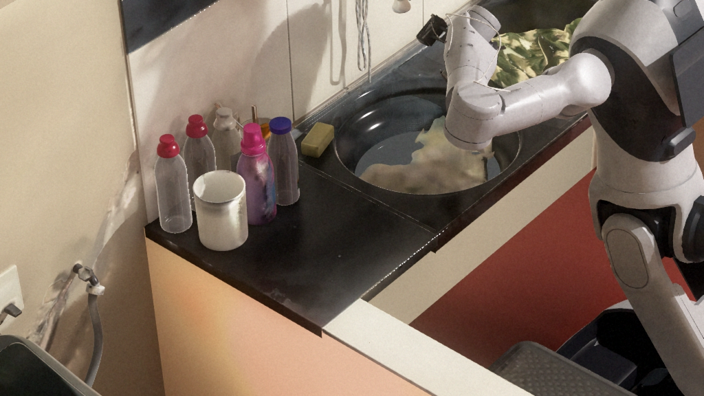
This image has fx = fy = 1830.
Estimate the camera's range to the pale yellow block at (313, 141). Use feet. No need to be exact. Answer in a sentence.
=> From the lens, the pale yellow block at (313, 141) is about 14 feet away.
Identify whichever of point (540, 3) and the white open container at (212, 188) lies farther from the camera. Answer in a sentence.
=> Measured from the camera, the farther of point (540, 3) and the white open container at (212, 188) is point (540, 3).
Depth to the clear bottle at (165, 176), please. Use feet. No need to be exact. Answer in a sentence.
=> From the look of it, the clear bottle at (165, 176) is 13 feet from the camera.
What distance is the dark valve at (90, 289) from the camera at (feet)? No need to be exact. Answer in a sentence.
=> The depth of the dark valve at (90, 289) is 13 feet.
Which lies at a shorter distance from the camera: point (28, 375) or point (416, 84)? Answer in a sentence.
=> Between point (28, 375) and point (416, 84), the one more in the foreground is point (28, 375).
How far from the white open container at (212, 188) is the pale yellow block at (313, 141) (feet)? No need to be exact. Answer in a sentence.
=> Taking depth into account, the pale yellow block at (313, 141) and the white open container at (212, 188) are 1 foot apart.
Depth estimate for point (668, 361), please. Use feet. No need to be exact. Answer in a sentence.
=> Point (668, 361) sits 14 feet from the camera.
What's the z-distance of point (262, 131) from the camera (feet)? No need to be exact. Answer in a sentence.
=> The estimated depth of point (262, 131) from the camera is 13 feet.
